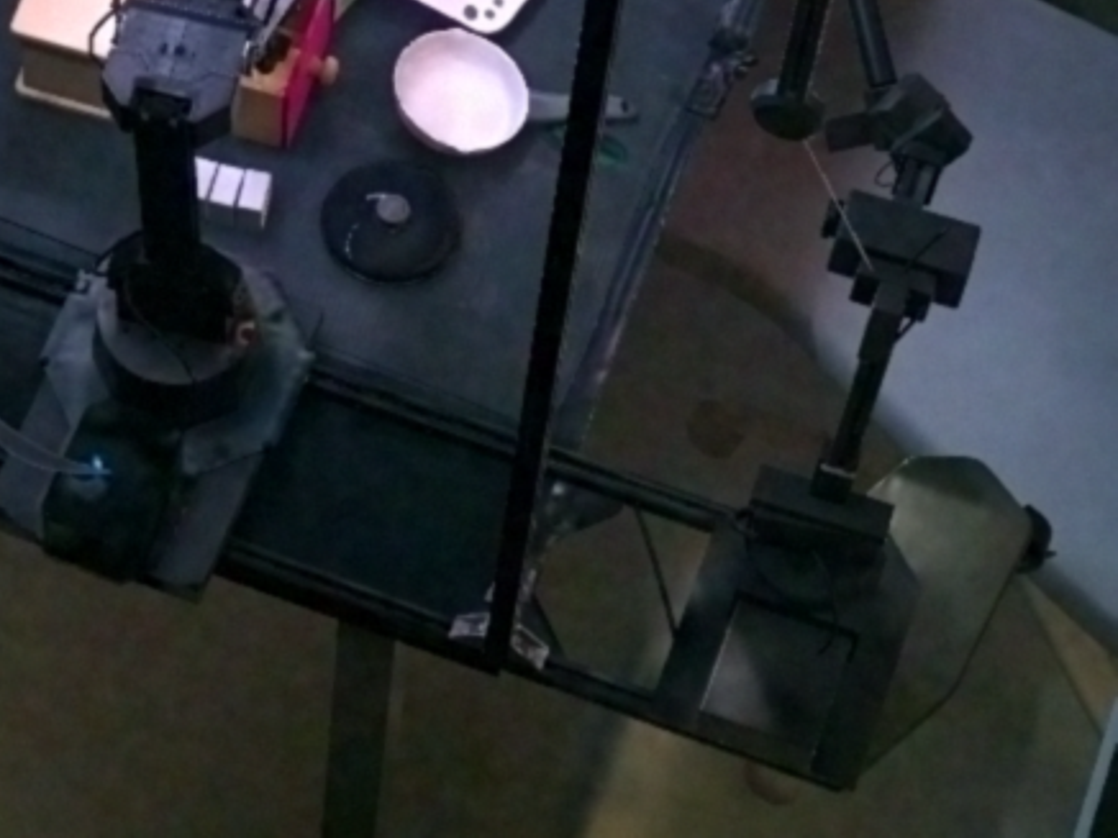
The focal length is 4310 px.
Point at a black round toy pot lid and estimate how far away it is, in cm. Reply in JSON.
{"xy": [385, 234], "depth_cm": 352.0}
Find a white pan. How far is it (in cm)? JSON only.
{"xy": [473, 75], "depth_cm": 360.7}
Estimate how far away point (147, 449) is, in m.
3.347
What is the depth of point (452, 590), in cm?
337.7
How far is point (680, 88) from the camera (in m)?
3.605
